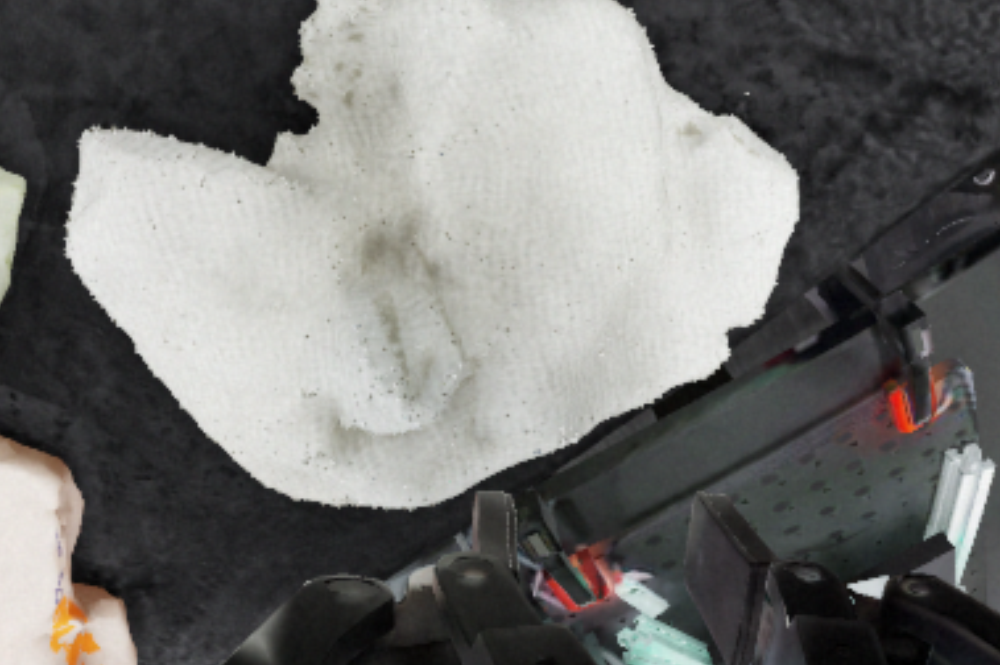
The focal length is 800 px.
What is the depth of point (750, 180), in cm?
28.2
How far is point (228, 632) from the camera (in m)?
0.42
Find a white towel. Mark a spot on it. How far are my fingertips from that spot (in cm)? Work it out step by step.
Where the fingertips would meet: at (595, 540), depth ≈ 17.1 cm
White towel: at (544, 130), depth ≈ 23.8 cm
Ahead = object depth - fingertip depth = 23.8 - 17.1 = 6.7 cm
Right of the fingertips ≈ -0.4 cm
Down from the fingertips ≈ -11.6 cm
Total distance = √(ahead² + right² + down²) = √(6.7² + (-0.4)² + (-11.6)²) = 13.4 cm
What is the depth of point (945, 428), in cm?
43.7
